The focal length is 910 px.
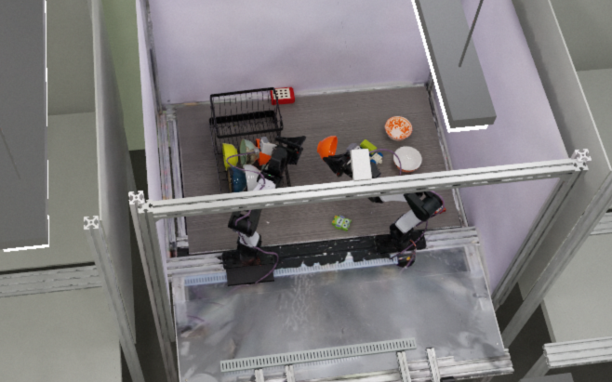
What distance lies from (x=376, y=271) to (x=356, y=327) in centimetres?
24.7

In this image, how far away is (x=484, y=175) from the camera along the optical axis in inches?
104.52

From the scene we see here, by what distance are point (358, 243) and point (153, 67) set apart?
1087mm

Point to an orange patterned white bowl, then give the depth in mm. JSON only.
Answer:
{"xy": [394, 124], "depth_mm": 3889}

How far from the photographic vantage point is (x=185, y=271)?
3.513 metres

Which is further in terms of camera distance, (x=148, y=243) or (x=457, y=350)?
(x=457, y=350)

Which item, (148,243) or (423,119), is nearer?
(148,243)

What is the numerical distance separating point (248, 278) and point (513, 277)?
0.991 meters

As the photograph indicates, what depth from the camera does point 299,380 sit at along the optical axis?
3328mm

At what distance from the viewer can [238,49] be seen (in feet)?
12.073

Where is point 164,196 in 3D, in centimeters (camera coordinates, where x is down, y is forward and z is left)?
(2.3, 373.2, 58.2)

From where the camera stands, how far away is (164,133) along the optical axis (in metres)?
3.886

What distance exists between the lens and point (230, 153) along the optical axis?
3.665 m

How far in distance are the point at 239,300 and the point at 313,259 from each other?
33.6cm

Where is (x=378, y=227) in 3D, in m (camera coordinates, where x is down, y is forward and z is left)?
(0.146, 3.667, -0.289)

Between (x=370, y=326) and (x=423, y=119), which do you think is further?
(x=423, y=119)

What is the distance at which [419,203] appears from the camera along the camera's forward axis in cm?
325.7

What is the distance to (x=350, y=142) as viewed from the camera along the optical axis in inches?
152.00
